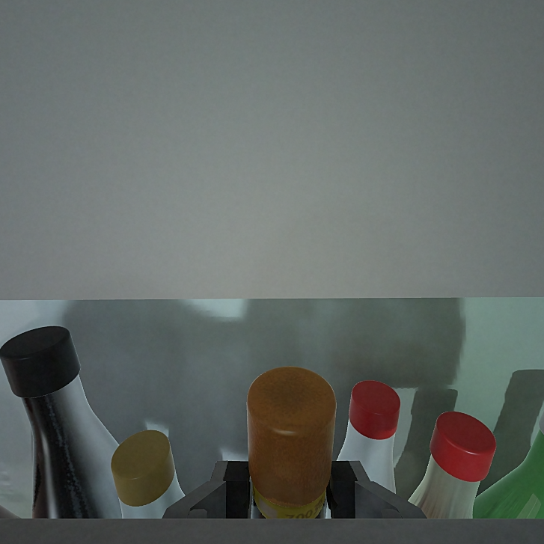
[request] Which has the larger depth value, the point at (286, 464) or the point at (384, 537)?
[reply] From the camera's viewpoint, the farther of the point at (286, 464) and the point at (384, 537) is the point at (286, 464).
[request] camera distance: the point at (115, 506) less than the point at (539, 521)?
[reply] Nope.
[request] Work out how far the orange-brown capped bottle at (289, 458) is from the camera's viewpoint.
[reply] Measured from the camera, the orange-brown capped bottle at (289, 458) is 98 millimetres away.
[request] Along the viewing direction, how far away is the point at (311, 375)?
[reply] In this image, the depth of the point at (311, 375) is roughly 117 millimetres.
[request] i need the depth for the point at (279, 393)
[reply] Seen from the camera, the point at (279, 393) lies at a depth of 108 millimetres.
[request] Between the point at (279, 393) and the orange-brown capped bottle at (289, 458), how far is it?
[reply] Measured point to point, the orange-brown capped bottle at (289, 458) and the point at (279, 393) are 20 millimetres apart.
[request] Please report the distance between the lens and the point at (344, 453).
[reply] The range from the camera to the point at (344, 453) is 190 millimetres.
